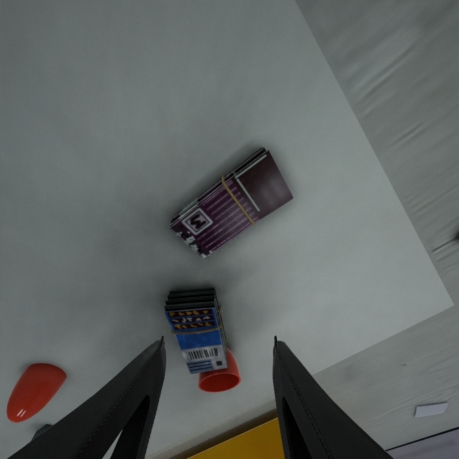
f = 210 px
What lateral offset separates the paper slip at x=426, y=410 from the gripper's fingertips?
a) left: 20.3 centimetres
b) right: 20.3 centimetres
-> b
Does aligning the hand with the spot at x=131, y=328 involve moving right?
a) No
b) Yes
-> a
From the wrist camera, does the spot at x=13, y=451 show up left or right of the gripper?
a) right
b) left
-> b
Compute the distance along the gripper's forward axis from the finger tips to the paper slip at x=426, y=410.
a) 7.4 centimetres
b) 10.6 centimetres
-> a
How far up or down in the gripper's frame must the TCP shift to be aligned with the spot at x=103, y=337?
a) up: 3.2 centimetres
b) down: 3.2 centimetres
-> b
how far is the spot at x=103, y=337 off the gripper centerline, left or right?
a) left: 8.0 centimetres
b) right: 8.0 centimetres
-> a
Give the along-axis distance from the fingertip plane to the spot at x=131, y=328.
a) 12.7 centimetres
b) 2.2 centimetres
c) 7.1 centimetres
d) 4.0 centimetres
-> d
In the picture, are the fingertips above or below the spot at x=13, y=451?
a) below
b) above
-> b
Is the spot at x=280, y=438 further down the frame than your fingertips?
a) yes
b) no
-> a
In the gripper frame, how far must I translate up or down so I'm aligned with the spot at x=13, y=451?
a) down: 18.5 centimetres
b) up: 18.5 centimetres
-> a
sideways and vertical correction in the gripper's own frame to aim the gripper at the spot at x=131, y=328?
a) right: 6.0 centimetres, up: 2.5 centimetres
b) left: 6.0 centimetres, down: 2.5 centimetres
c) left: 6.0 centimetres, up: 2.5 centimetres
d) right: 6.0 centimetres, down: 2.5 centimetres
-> b
